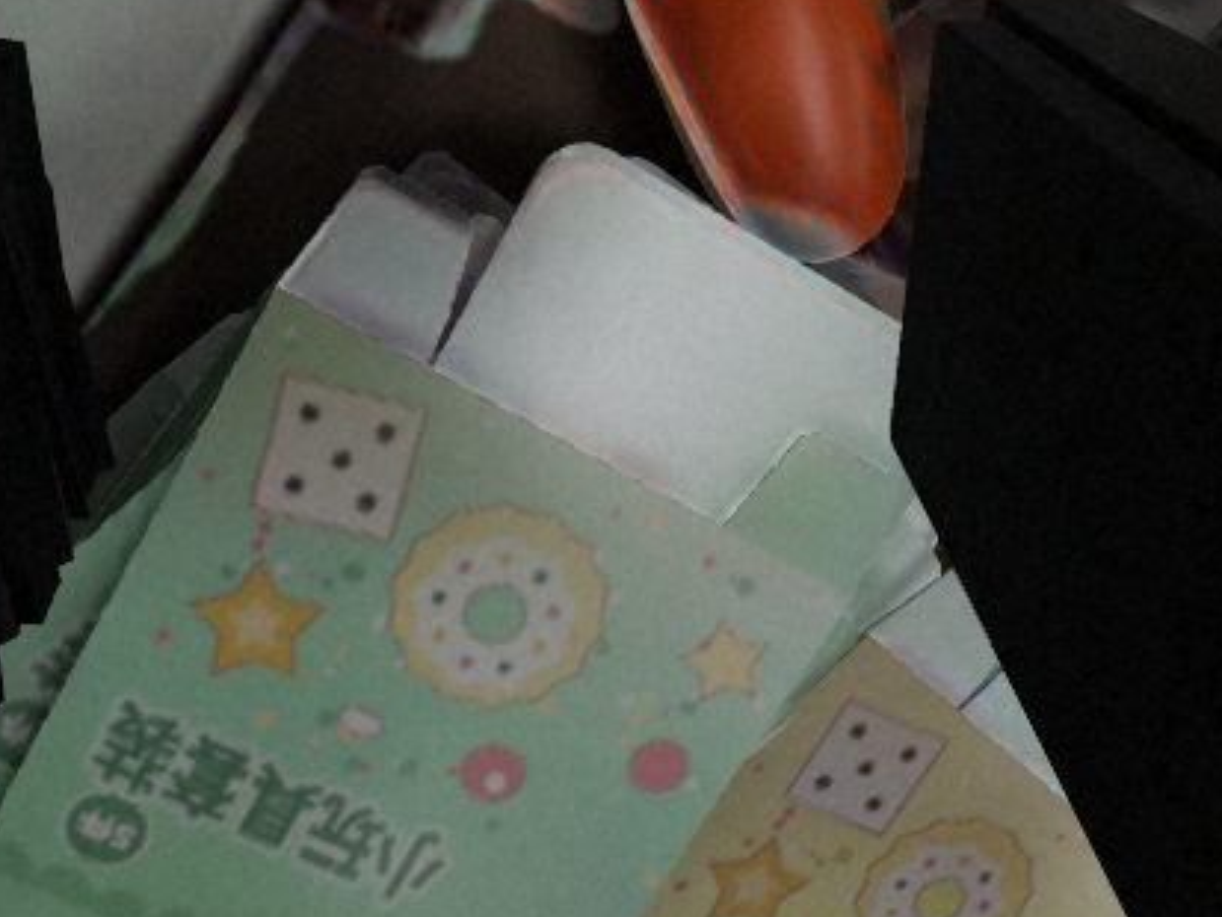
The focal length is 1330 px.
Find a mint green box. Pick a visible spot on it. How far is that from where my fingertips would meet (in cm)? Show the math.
Where the fingertips would meet: at (489, 258), depth ≈ 8.1 cm
Mint green box: at (312, 880), depth ≈ 17.8 cm
Ahead = object depth - fingertip depth = 17.8 - 8.1 = 9.7 cm
Right of the fingertips ≈ -2.6 cm
Down from the fingertips ≈ 7.0 cm
Straight-line distance = √(ahead² + right² + down²) = √(9.7² + (-2.6)² + 7.0²) = 12.2 cm
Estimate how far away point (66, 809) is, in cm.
17.1
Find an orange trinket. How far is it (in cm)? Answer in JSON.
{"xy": [815, 90], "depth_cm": 16.1}
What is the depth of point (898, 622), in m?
0.18
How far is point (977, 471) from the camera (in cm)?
6.9
